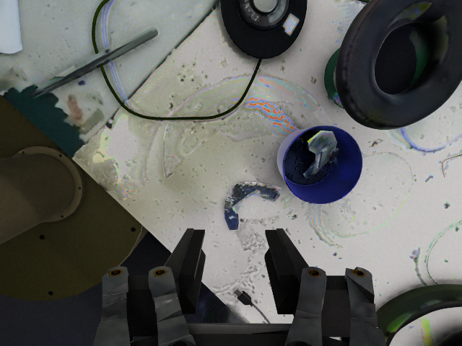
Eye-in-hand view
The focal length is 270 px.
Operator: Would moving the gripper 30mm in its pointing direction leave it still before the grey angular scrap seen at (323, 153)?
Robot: yep
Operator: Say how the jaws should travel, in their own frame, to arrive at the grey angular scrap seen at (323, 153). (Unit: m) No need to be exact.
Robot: 0.08m to the right, then 0.05m up, then 0.06m forward
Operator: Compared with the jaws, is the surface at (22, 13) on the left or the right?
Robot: left
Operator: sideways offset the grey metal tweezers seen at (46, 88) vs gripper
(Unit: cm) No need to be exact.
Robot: 17cm to the left
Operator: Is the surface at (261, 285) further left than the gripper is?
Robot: nope
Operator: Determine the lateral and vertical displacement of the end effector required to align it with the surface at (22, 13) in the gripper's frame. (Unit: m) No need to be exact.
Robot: 0.19m to the left, then 0.18m up
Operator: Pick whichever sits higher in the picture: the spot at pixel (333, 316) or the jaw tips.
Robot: the jaw tips
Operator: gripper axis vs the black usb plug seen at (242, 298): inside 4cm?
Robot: nope
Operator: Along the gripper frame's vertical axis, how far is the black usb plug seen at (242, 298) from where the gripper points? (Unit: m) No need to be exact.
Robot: 0.11m down
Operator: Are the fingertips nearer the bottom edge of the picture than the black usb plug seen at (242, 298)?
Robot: nope
